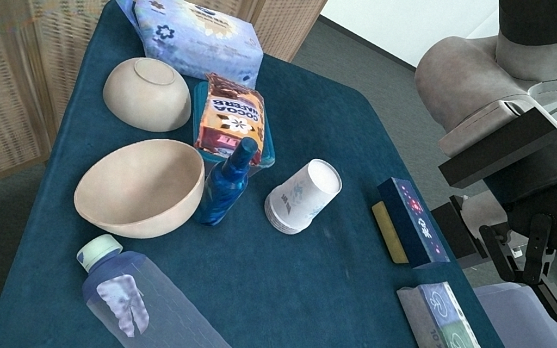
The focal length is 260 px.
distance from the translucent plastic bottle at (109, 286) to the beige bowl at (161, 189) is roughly 13 centimetres
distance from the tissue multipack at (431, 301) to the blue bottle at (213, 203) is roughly 35 centimetres
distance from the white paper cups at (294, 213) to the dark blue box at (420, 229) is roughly 24 centimetres
